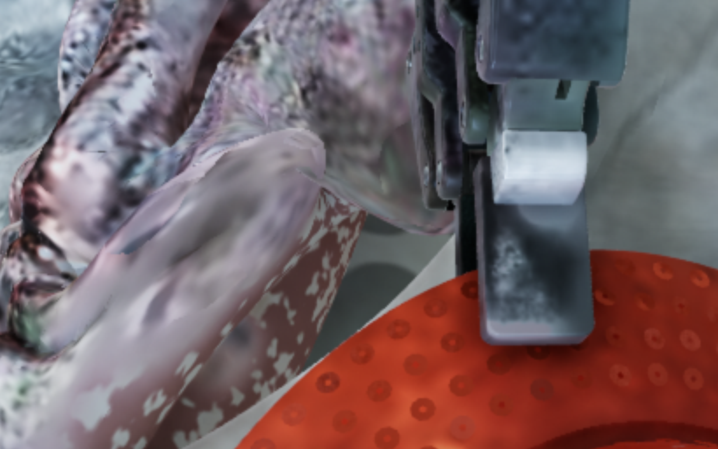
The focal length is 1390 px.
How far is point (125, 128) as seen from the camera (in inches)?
14.79

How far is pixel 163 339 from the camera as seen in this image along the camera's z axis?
14.47 inches

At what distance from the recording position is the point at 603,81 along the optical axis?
0.261m

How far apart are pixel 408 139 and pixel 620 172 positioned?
0.068 meters

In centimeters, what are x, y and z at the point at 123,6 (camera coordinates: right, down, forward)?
(-6.4, -6.0, 39.0)

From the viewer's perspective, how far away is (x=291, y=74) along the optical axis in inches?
15.24

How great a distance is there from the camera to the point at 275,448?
0.874ft

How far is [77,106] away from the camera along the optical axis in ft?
1.221

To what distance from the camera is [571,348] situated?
0.275 metres

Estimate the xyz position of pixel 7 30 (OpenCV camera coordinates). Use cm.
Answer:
(-14.7, -8.2, 61.1)

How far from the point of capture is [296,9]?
395mm

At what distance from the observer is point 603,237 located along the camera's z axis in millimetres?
338

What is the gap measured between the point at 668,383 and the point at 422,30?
0.316 feet

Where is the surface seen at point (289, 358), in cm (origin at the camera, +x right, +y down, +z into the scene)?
(-2.1, 4.3, 46.1)

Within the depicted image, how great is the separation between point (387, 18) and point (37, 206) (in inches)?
4.16
